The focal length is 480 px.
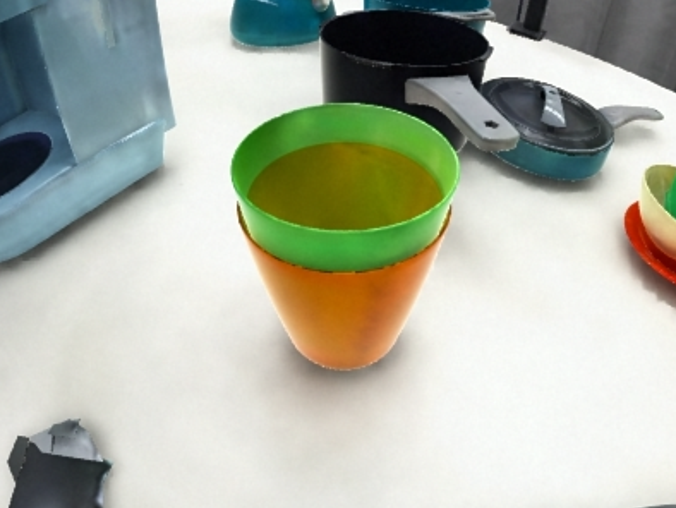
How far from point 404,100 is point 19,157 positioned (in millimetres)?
256

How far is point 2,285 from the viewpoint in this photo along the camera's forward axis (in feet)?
0.833

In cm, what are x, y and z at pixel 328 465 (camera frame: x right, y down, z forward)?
(-0.5, 8.5, 18.1)

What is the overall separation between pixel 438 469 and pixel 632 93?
1.569 ft

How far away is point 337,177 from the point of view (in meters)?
0.208

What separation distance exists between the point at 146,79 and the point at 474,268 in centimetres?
22.9

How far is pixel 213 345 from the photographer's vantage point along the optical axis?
0.734ft

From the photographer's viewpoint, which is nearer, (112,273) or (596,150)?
(112,273)

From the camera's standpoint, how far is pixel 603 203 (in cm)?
30.1

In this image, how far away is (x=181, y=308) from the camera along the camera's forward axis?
0.240 metres

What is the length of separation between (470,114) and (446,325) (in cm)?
10.7

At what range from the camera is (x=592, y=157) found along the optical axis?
0.297 metres

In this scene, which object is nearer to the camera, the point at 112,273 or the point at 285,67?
the point at 112,273

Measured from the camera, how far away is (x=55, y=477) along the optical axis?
0.171 metres

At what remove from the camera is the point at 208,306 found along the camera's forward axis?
241 millimetres

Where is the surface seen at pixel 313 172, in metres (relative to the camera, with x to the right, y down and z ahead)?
(-0.011, -0.035, 0.204)

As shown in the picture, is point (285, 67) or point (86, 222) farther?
point (285, 67)
